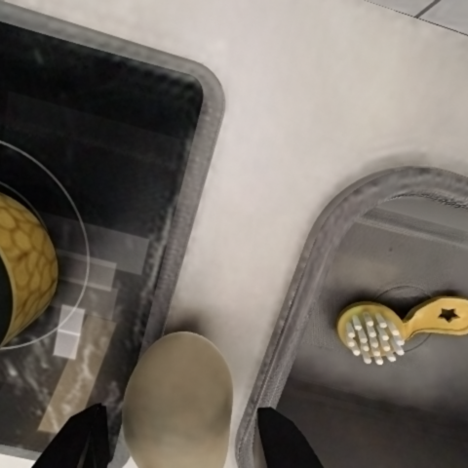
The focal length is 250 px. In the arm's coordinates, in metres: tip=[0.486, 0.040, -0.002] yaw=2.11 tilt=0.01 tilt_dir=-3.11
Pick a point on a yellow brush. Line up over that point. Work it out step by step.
Yellow brush: at (371, 335)
Where the gripper would land: (185, 372)
Gap right in the picture ~ 0.118 m
Gap up in the picture ~ -0.008 m, ignoring height (the point only appears above the landing spot because of the viewpoint)
Picture right, in the arm's axes = (cos(yaw), sin(yaw)) = (cos(2.11), sin(2.11)) = (-0.513, 0.858)
Picture up, in the arm's axes = (-sin(yaw), cos(yaw)) = (-0.858, -0.513)
Move = gap right * picture right + gap up * picture up = 0.118 * (-0.513, 0.858) + (-0.008) * (-0.858, -0.513) = (-0.054, 0.105) m
Target = tip + move = (0.486, 0.040) + (-0.054, 0.105) = (0.432, 0.145) m
Length of the move = sqrt((-0.054)**2 + 0.105**2) = 0.118 m
Already lined up (within 0.02 m)? 0.118 >= 0.02, so no
